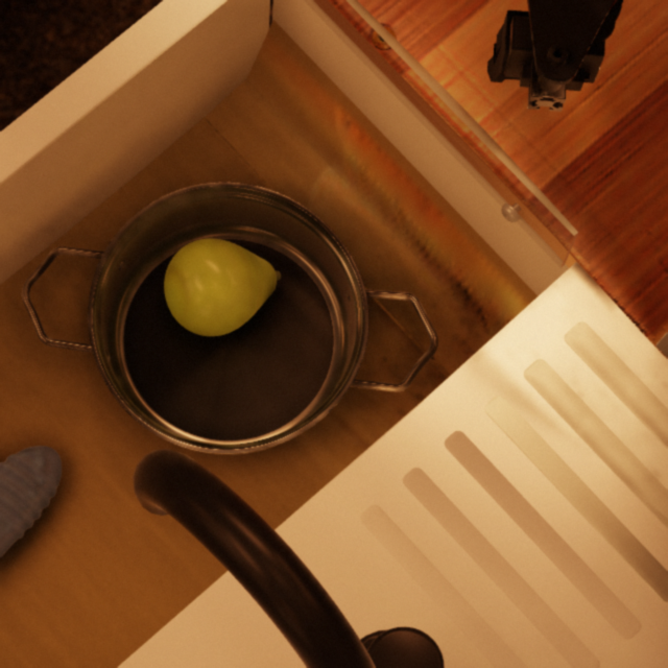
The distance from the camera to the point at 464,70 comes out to 83.7 centimetres.
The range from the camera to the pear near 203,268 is 88.3 centimetres.
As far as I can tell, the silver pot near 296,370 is 90.9 centimetres from the camera.
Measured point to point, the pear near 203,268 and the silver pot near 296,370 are 5.5 centimetres apart.
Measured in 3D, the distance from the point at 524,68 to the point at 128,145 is 20.6 centimetres.
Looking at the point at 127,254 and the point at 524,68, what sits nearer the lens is the point at 524,68.
